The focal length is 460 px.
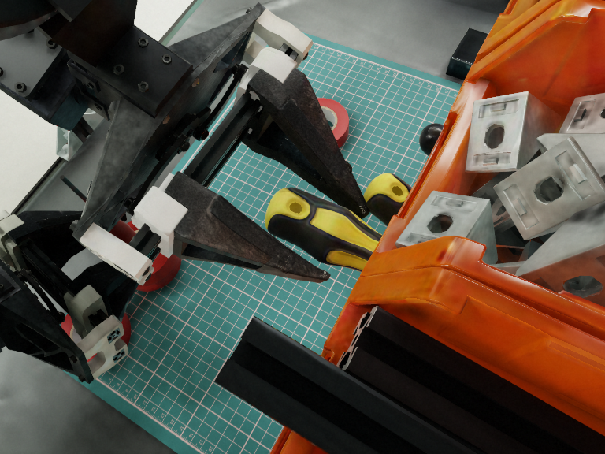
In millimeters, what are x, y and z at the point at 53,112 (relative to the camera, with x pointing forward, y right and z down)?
(210, -117, -54)

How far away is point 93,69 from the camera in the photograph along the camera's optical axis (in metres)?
0.188

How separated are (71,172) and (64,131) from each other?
46mm

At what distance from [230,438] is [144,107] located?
284 millimetres

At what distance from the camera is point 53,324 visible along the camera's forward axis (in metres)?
0.294

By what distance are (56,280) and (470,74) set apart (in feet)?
0.980

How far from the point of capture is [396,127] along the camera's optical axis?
0.485 metres

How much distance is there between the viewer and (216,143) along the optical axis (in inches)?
8.64

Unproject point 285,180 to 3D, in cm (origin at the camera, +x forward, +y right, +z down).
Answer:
(46.8, -1.8, -4.8)

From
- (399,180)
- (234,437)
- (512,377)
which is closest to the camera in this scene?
(512,377)

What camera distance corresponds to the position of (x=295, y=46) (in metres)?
0.236

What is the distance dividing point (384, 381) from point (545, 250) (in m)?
0.058

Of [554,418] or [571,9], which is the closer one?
[554,418]

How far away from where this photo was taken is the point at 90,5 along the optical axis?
158 mm

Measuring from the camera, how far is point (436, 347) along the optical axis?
126 millimetres

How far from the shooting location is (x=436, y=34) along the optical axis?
539 millimetres

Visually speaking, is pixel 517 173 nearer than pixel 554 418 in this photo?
No

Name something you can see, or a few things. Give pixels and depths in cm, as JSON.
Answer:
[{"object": "silver corner bracket", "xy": [526, 194], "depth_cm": 14.3}]
